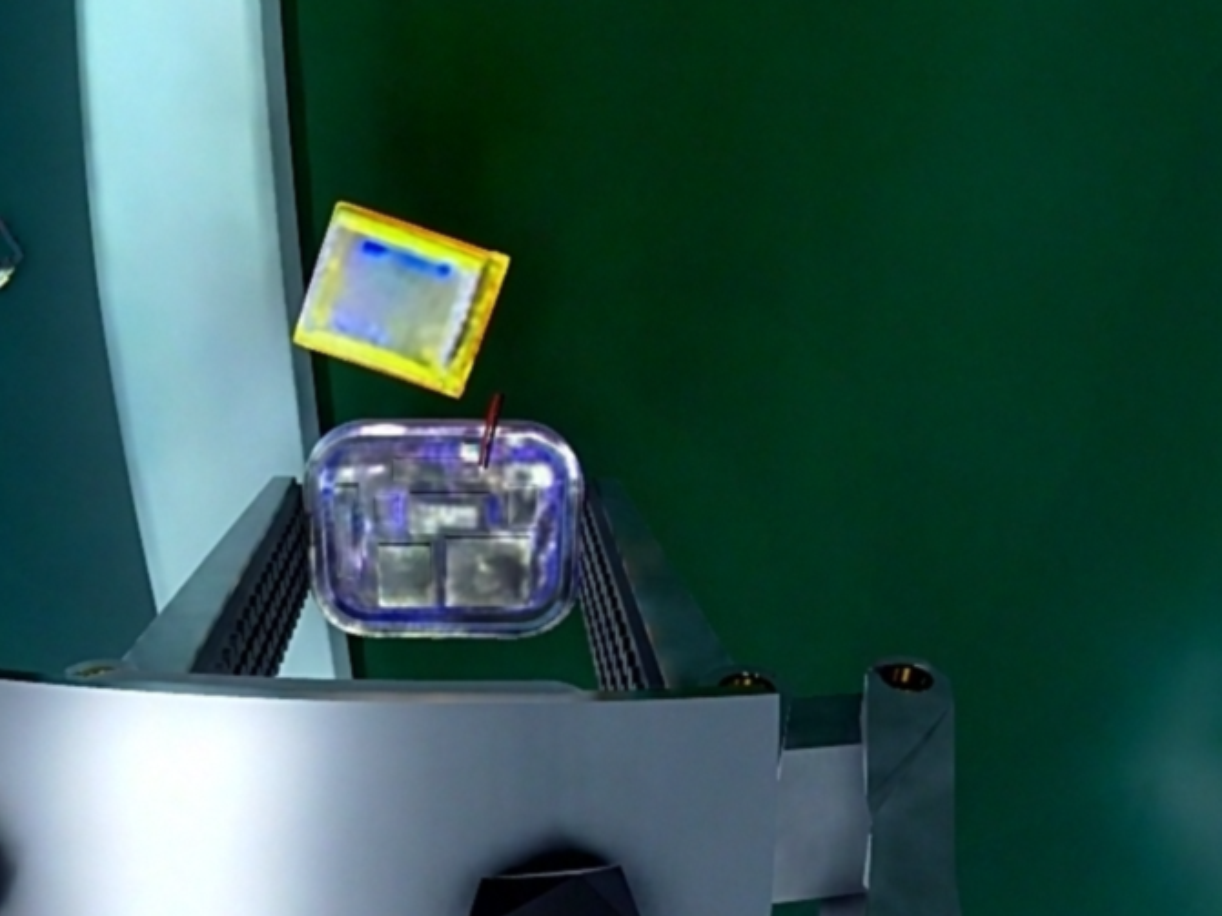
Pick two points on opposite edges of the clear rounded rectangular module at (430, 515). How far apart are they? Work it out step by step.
Physical span ≈ 4.9 cm
Opposite edges: (304, 515), (580, 515)
Span in the image = 580 - 304 = 276 px
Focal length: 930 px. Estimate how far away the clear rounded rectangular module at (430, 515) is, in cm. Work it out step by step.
Distance from the camera = focal length * physical span / span in the image = 930 * 4.9 / 276 = 16.5 cm
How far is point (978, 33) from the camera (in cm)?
19.3
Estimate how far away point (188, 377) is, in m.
0.195
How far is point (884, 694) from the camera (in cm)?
8.8
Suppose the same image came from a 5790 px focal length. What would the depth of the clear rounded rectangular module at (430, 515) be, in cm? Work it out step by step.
Distance from the camera = focal length * physical span / span in the image = 5790 * 4.9 / 276 = 102.8 cm
